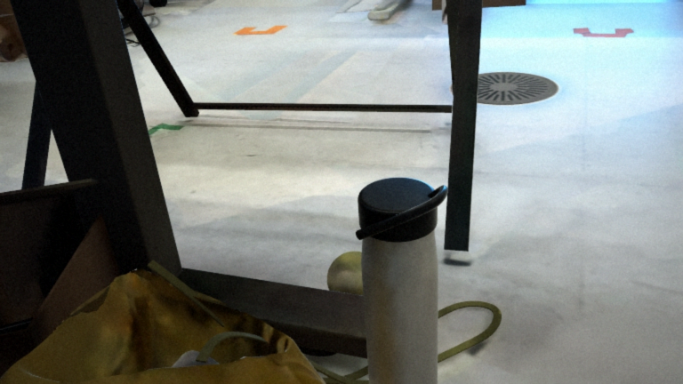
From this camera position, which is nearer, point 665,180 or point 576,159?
point 665,180

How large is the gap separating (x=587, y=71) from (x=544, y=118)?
1.071 feet

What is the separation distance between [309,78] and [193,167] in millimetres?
530

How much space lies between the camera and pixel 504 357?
0.627 m

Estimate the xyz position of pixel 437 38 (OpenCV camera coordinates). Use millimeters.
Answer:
(282, -453, 1801)

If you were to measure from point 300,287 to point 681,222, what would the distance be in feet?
1.746

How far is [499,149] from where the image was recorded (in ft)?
3.536

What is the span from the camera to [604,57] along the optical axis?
4.965 feet

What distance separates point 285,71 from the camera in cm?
161.5

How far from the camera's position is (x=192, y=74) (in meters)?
1.661

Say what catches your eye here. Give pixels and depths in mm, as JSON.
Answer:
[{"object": "flask", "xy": [408, 211], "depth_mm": 383}]

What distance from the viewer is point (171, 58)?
183.5 centimetres

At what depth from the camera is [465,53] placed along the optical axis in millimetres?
805

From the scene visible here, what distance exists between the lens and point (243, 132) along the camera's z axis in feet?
4.097

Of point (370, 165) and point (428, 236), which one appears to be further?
point (370, 165)

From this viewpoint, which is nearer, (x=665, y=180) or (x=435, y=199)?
(x=435, y=199)

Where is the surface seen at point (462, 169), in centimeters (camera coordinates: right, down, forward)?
(15.7, -2.9, 78.7)

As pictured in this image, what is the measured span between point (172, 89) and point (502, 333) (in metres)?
0.883
